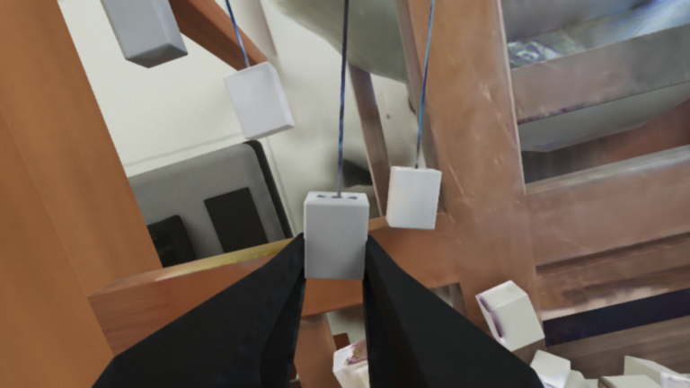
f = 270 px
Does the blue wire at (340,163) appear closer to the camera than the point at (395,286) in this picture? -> No.
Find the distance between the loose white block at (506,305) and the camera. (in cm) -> I'd say 15.6 cm.
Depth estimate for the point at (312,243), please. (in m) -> I'd estimate 0.104 m.
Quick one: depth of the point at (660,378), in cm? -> The depth is 14.9 cm.
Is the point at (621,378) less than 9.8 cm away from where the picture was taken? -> No.
